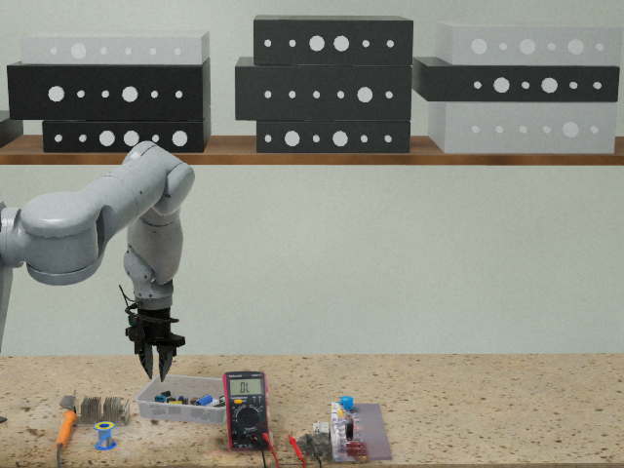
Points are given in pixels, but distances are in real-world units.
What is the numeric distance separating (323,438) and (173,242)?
490 millimetres

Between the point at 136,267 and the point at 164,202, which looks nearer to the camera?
the point at 164,202

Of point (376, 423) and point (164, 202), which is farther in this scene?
point (376, 423)

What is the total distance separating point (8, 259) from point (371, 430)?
863 mm

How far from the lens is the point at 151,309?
220.5 centimetres

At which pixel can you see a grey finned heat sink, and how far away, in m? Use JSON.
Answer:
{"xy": [87, 408], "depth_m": 2.231}

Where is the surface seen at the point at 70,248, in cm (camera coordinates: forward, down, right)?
(166.8, 2.2, -36.9)

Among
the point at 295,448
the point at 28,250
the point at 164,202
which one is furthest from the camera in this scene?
the point at 295,448

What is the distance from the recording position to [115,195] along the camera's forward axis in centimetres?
177.5

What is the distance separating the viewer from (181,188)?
192.2 centimetres

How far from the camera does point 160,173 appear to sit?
6.167 ft

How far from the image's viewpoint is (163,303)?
2.210 metres

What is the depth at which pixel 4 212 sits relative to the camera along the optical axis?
1.687 metres

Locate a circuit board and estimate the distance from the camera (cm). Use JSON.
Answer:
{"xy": [351, 432], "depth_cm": 214.5}

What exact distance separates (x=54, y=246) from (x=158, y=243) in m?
0.426

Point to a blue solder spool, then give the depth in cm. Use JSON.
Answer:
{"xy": [104, 440], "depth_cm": 212.2}

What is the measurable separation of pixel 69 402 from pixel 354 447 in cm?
59.5

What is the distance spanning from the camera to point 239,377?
85.91 inches

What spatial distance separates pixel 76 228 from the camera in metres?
1.657

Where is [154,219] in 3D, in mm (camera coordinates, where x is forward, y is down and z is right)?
(2023, -26, -292)
